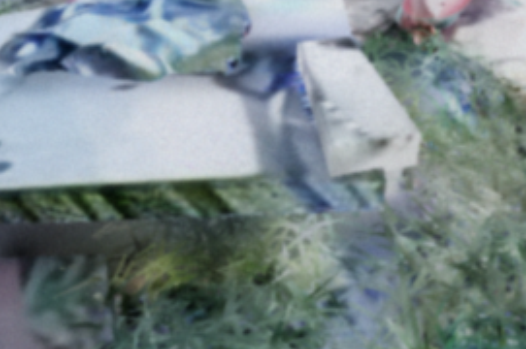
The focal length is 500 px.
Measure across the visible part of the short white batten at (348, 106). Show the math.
True size: about 2.7 cm
Edge pixels: (314, 116), (392, 94)
Size in pixels = sqrt((392 - 314)^2 + (116 - 94)^2) = 81 px
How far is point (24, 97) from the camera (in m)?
0.19
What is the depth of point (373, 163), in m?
0.14
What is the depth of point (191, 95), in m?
0.18
